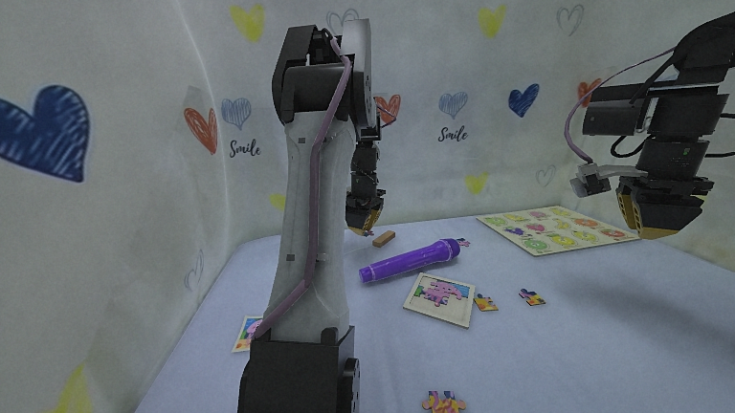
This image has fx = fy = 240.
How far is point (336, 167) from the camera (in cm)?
21.4
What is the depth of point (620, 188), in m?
0.40
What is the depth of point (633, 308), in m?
0.40
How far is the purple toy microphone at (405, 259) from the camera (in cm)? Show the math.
Actual span: about 23.3 cm
Opposite edges: (358, 273), (459, 245)
Span in the image = sqrt((459 - 358)^2 + (273 - 245)^2) = 105 px
Distance from the camera = focal length * actual span / span in the image = 240 * 23.3 / 105 = 53.3 cm
